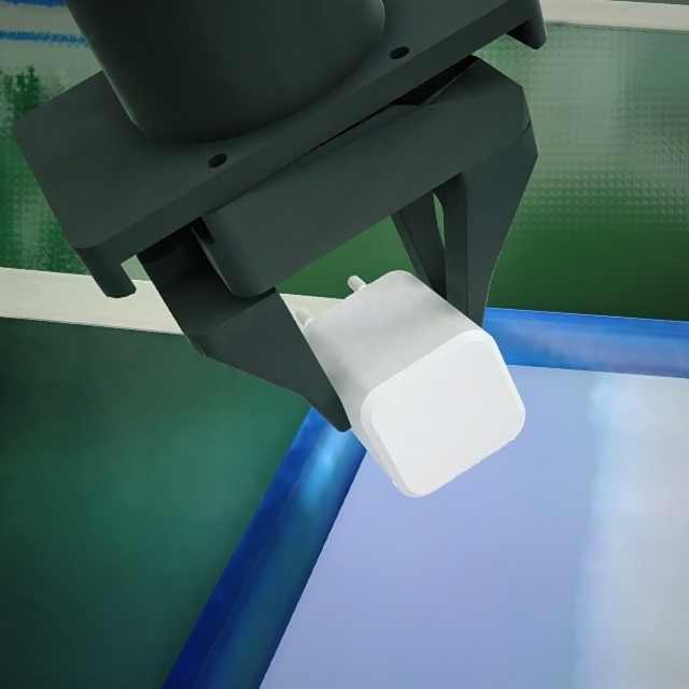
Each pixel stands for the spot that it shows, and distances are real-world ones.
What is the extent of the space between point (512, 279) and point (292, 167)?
35.7 cm

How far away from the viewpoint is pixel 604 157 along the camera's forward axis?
0.647 meters

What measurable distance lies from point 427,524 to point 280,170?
223 millimetres

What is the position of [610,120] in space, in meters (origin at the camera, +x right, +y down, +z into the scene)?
(0.174, -0.146, 0.689)

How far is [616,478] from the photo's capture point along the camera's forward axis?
1.350 ft

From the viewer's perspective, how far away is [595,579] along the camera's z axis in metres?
0.372

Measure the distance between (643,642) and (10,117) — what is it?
519mm

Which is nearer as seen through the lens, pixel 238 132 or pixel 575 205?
pixel 238 132

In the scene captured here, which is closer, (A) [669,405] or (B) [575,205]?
(A) [669,405]

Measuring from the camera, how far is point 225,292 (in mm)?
215

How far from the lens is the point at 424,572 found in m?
0.374

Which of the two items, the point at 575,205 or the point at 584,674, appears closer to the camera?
the point at 584,674

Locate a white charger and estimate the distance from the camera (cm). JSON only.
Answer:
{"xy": [445, 417], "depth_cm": 25.3}

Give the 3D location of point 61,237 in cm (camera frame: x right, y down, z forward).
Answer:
(-15.2, -5.8, 56.8)

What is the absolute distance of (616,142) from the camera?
66.3cm

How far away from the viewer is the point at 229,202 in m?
0.195

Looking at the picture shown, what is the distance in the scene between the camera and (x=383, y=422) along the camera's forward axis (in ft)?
0.811

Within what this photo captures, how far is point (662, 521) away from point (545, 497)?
4.4cm
